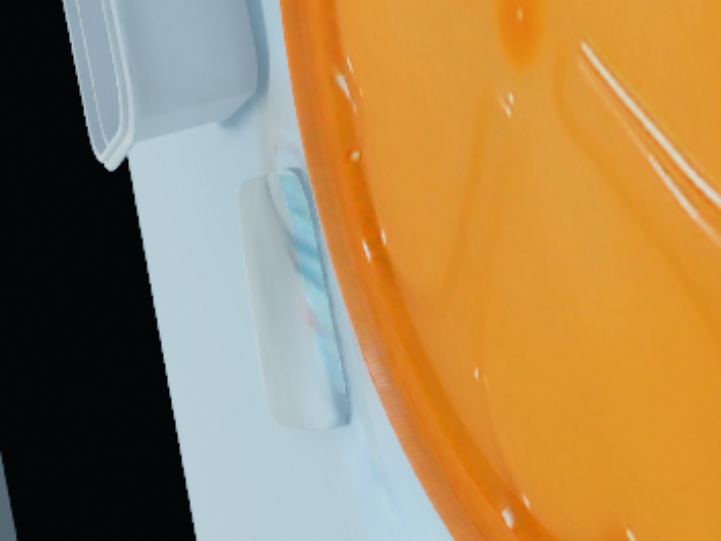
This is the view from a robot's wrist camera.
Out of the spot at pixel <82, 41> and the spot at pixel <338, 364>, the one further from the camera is the spot at pixel <82, 41>.
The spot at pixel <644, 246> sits 8 inches from the camera.
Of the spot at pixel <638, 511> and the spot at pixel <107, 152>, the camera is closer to the spot at pixel <638, 511>.
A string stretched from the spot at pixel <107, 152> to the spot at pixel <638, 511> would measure 10 inches.
